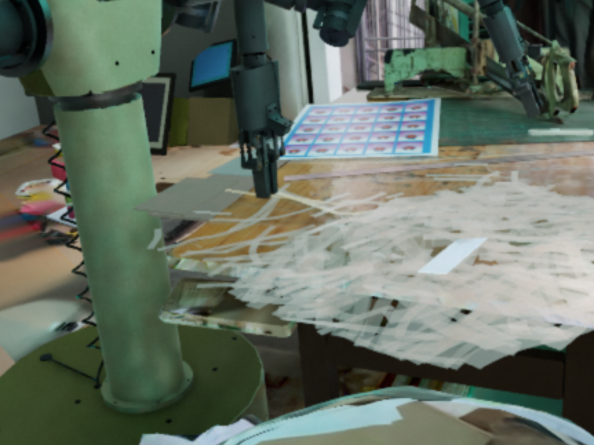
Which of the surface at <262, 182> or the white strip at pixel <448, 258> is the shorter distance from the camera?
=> The white strip at pixel <448, 258>.
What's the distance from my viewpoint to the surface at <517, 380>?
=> 101.5 centimetres.
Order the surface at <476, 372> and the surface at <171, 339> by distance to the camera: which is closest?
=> The surface at <476, 372>.
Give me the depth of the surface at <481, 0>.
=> 140.2 centimetres.
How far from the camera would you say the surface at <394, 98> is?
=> 187.6 centimetres.
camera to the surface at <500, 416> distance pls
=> 64.4 centimetres.
